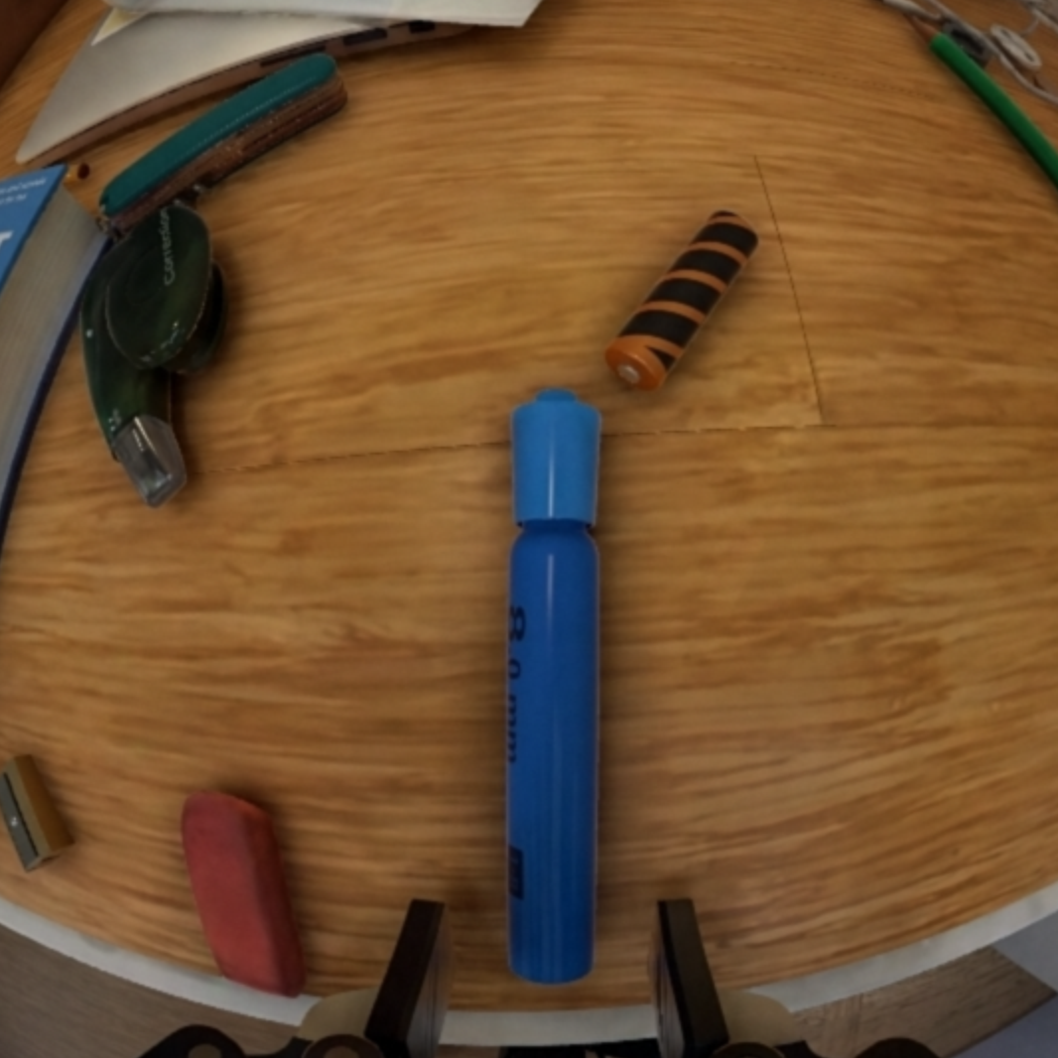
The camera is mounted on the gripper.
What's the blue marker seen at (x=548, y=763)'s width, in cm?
1.7

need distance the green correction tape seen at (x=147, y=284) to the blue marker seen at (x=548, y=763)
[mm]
148

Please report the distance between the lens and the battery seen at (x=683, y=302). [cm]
12.1

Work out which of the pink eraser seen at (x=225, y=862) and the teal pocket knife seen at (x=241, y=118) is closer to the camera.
pink eraser

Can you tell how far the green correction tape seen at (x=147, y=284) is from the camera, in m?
0.117

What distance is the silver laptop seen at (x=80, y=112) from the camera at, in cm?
14.3

